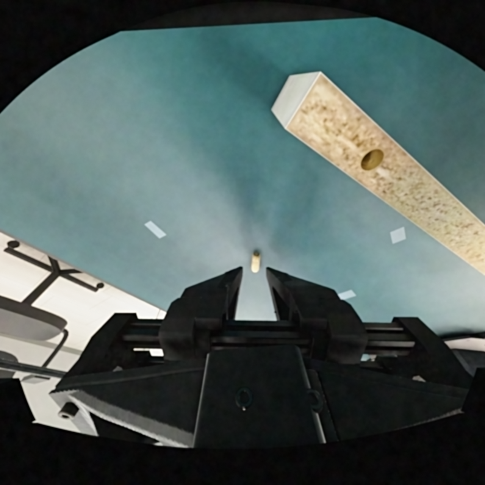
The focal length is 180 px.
Query: If the end effector wanted to touch pixel (461,343), how should it shift along each of its own axes?
(A) 31.0 cm left, 15.3 cm up, 4.2 cm forward (B) 31.0 cm right, 15.3 cm up, 4.2 cm forward (C) 31.0 cm right, 15.3 cm down, 4.2 cm forward (D) 31.0 cm left, 15.3 cm down, 4.2 cm forward
Result: (C) 31.0 cm right, 15.3 cm down, 4.2 cm forward
Query: Estimate the gripper-frame move that brings the fingertips to pixel (64,224).
(A) 17.6 cm left, 3.7 cm down, 1.2 cm forward (B) 17.6 cm right, 3.7 cm down, 1.2 cm forward (C) 17.6 cm left, 3.7 cm up, 1.2 cm forward (D) 17.6 cm right, 3.7 cm up, 1.2 cm forward
Result: (C) 17.6 cm left, 3.7 cm up, 1.2 cm forward
Query: Is the target, pixel (191,266), left or right of where the fingers are?
(A) left (B) right
Result: (A) left
